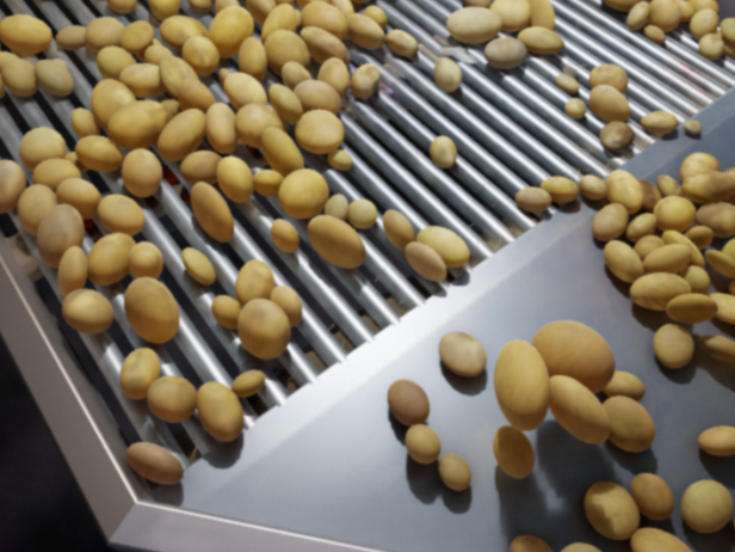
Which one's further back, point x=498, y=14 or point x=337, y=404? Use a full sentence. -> From the camera's viewpoint, the farther of point x=498, y=14 and point x=337, y=404 is point x=498, y=14.
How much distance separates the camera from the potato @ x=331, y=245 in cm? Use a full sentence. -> In this image, the depth of the potato @ x=331, y=245 is roughly 51.7 cm.
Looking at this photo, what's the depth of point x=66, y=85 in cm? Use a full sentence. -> Seen from the camera, point x=66, y=85 lies at a depth of 66.3 cm.
